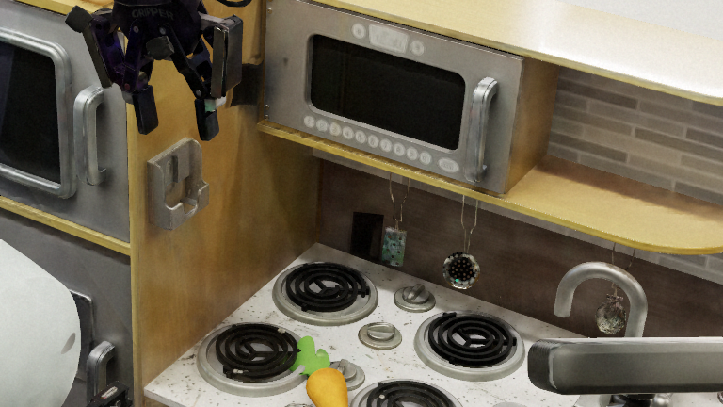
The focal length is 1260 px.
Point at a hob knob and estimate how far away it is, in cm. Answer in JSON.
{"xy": [375, 333], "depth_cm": 153.0}
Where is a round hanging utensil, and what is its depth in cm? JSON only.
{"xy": [476, 266], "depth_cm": 154.1}
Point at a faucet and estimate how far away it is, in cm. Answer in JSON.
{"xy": [569, 287], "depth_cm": 137.6}
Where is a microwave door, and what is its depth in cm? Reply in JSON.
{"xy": [437, 119], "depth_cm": 137.0}
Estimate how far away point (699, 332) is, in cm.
149.4
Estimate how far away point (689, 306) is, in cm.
148.8
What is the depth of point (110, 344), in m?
1.43
